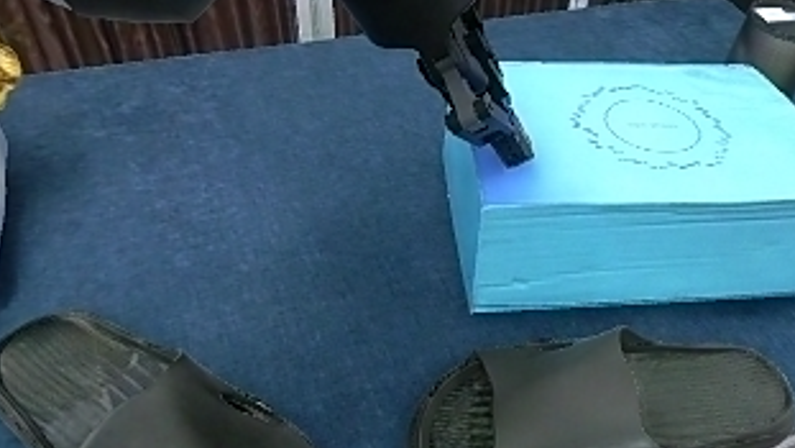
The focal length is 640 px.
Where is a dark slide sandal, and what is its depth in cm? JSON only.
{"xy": [658, 403], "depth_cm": 44.8}
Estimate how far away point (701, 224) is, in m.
0.443
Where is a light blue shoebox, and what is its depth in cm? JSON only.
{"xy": [602, 188], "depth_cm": 43.3}
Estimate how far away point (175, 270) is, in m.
0.505
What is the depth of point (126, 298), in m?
0.483
